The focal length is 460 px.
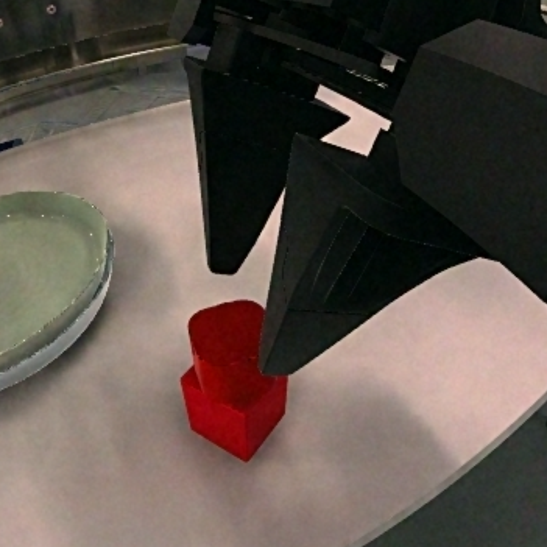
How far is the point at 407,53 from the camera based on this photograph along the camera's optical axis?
8.7cm

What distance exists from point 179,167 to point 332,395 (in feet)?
0.84

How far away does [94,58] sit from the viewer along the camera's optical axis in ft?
1.43

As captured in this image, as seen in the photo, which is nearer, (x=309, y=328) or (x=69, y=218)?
(x=309, y=328)

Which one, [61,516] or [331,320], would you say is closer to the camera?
[331,320]

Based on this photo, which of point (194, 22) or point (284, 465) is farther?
point (284, 465)

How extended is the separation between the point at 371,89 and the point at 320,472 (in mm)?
144

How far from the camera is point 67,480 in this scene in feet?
0.54

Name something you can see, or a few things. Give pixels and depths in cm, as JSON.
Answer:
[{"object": "red block", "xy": [245, 396], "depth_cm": 15.8}]

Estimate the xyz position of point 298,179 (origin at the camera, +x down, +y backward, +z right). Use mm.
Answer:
(-18, -85, 5)

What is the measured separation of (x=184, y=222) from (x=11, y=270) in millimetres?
124

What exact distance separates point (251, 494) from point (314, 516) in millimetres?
26

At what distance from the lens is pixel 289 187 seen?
90 millimetres

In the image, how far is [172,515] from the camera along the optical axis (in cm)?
15.8

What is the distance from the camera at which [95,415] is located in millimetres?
192

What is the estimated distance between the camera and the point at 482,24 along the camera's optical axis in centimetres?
5.6

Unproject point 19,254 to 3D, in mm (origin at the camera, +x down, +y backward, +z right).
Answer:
(-12, -265, -166)

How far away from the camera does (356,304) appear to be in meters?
0.11
